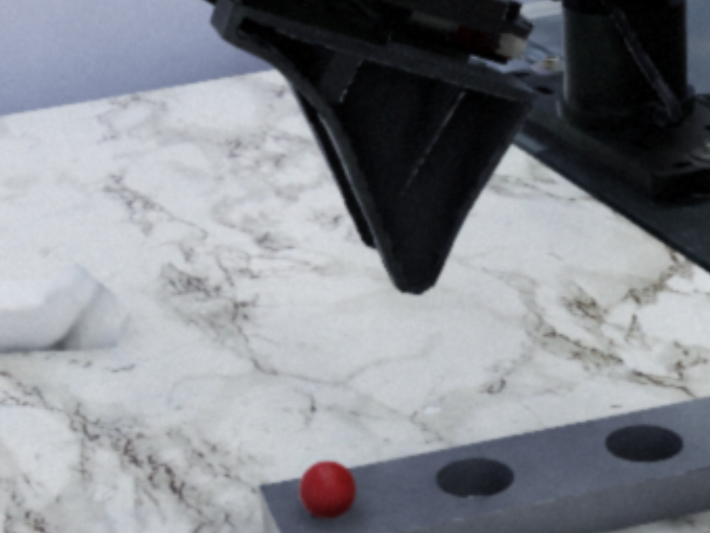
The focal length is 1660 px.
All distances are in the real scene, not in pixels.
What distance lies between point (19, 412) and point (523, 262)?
0.766 feet

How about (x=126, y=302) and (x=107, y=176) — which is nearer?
(x=126, y=302)

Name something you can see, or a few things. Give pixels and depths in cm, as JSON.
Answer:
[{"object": "long grey block", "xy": [521, 479], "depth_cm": 52.9}, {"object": "ball", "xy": [333, 494], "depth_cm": 51.2}]

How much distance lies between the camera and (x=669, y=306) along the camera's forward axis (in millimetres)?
682

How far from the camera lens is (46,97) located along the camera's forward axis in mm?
1082

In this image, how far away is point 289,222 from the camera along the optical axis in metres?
0.806

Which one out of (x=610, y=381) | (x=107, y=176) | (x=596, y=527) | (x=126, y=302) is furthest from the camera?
(x=107, y=176)

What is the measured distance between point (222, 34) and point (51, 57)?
0.619 m

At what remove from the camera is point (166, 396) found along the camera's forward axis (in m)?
0.641

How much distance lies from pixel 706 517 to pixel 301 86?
188 millimetres

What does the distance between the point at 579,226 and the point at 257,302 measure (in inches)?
6.23

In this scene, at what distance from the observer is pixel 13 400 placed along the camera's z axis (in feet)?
2.127

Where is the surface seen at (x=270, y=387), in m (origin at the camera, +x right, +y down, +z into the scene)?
(-0.033, 0.047, 0.641)

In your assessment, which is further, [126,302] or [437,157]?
[126,302]

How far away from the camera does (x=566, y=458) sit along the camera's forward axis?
1.770ft

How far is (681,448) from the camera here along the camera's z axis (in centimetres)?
54.6

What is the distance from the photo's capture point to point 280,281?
739mm

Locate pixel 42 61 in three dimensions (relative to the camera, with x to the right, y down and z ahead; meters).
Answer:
(-0.203, -0.133, 1.073)
